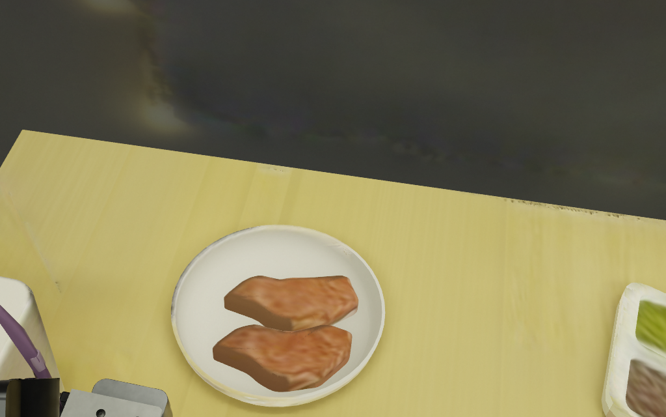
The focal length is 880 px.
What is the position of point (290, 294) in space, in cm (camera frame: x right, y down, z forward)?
(-4.3, 8.5, 88.3)

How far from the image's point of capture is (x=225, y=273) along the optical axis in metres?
0.920

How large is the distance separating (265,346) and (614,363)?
334 millimetres

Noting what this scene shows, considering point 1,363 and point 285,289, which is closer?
point 1,363

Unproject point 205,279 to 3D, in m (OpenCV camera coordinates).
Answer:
(-0.132, 0.073, 0.910)

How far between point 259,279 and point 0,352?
29.2cm

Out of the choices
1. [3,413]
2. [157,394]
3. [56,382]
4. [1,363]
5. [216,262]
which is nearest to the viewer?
[3,413]

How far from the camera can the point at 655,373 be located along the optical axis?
33.70 inches

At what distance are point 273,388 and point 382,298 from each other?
0.457 ft

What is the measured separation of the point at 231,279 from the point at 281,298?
0.068m

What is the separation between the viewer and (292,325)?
865 millimetres

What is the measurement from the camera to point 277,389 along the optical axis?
826 mm

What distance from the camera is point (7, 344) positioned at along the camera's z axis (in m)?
0.670

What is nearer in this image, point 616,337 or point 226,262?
point 616,337

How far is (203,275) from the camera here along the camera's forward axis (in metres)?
0.909

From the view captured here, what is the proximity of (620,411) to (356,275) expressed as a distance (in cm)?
28.6

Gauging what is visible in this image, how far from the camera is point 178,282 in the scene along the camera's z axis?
874mm

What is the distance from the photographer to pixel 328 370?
832 mm

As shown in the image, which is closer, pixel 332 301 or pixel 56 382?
pixel 56 382

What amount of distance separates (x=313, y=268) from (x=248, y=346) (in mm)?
129

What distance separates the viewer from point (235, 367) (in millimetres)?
844

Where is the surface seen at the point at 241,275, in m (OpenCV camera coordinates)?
(-0.095, 0.069, 0.922)

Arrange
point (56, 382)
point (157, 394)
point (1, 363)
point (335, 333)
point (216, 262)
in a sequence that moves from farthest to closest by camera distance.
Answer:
point (216, 262) > point (335, 333) > point (1, 363) > point (157, 394) > point (56, 382)
